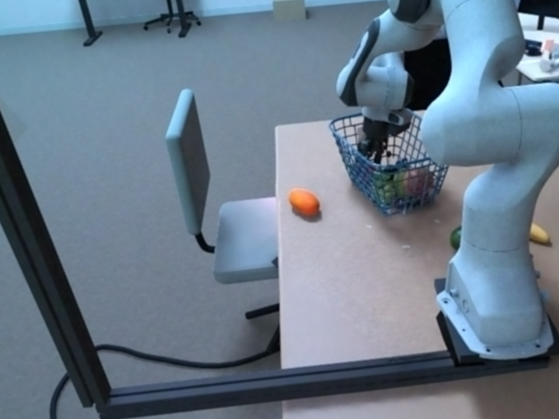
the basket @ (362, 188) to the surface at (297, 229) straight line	0.7 feet
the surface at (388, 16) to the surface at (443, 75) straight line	6.7 feet
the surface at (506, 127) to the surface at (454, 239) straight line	1.7 feet
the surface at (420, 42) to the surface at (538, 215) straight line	1.8 feet
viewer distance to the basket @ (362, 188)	5.2 feet
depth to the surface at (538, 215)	4.7 feet
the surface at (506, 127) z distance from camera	2.7 feet
